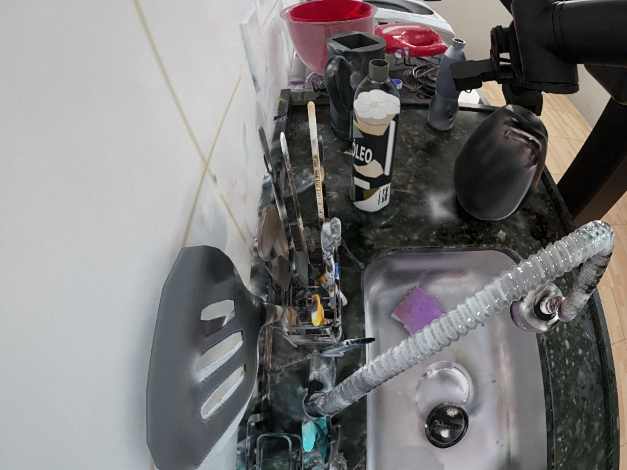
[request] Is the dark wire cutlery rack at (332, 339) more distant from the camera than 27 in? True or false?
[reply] false
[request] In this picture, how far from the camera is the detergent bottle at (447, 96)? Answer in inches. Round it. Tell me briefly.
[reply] Looks like 20 in.
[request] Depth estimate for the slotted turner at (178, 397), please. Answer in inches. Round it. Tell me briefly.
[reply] 5 in or so.
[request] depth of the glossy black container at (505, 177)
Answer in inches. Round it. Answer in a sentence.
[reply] The glossy black container at (505, 177) sits about 13 in away.
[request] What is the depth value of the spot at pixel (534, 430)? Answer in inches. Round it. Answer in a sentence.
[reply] I'd estimate 12 in.
